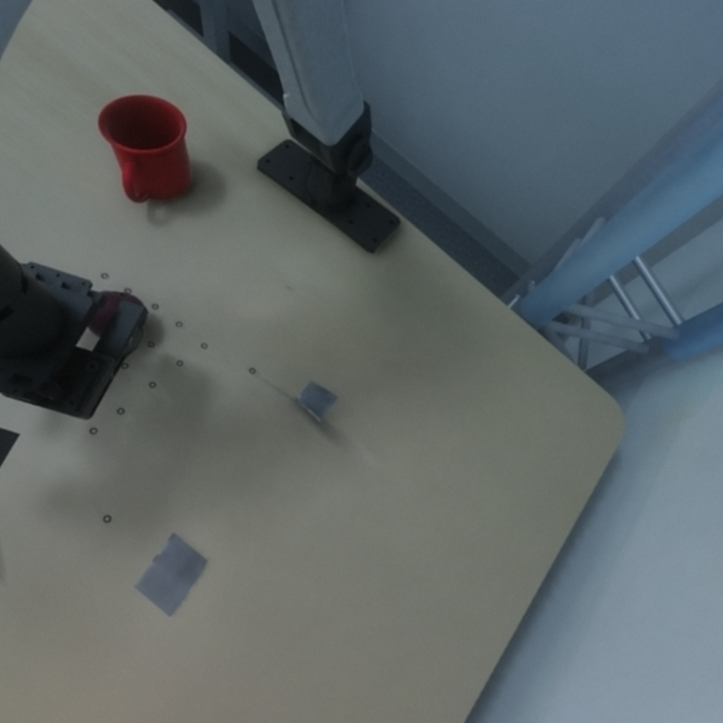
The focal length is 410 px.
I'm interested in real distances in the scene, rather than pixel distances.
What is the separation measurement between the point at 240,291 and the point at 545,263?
608mm

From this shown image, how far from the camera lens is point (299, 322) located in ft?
1.594

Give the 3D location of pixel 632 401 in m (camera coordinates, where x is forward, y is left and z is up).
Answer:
(0.704, -0.460, -0.068)

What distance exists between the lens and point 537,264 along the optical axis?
0.835 m

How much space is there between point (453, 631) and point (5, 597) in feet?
1.280

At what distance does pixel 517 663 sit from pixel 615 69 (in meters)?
1.237

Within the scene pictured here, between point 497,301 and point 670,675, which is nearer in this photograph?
point 670,675

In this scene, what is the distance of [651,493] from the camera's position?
49.6 centimetres

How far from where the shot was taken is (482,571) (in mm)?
425

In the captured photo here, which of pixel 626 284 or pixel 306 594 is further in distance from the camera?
pixel 626 284

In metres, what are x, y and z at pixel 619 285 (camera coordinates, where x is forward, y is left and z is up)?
(0.704, -0.440, 0.129)

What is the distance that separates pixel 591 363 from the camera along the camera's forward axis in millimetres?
1019

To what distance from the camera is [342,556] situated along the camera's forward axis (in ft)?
1.323

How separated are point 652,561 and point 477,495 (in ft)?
0.589

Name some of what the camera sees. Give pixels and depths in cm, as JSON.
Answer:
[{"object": "red mug", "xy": [150, 129], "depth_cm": 50.0}]

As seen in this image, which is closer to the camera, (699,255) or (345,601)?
(345,601)

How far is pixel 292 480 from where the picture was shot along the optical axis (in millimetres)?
419

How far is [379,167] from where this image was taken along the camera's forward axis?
5.325 feet
